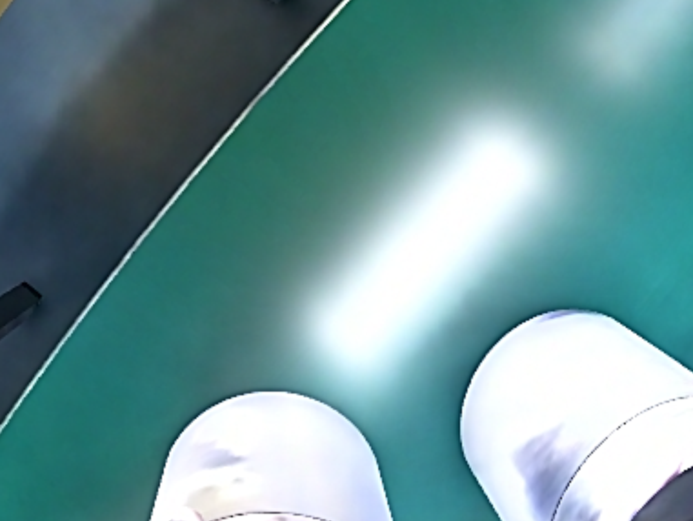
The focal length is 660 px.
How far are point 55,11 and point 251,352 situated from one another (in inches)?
34.37

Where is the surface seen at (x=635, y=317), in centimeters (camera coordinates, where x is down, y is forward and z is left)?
(2.2, 27.1, -12.7)

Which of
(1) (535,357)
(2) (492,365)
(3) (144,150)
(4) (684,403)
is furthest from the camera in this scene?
(3) (144,150)

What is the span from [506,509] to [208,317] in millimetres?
133

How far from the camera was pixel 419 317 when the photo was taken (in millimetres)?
261

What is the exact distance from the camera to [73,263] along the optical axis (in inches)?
38.39

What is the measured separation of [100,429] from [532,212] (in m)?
0.198

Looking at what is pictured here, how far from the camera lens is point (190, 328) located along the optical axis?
25.2 cm

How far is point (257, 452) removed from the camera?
207mm

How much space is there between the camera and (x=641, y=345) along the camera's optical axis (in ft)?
0.738

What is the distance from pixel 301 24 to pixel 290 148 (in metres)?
0.773

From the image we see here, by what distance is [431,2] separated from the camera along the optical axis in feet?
0.786

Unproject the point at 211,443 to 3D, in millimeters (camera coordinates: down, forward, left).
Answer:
(64, 222, 47)

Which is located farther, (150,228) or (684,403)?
(150,228)

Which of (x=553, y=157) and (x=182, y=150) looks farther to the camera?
(x=182, y=150)

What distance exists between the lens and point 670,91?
0.255 meters

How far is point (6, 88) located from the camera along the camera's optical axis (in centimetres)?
91.4
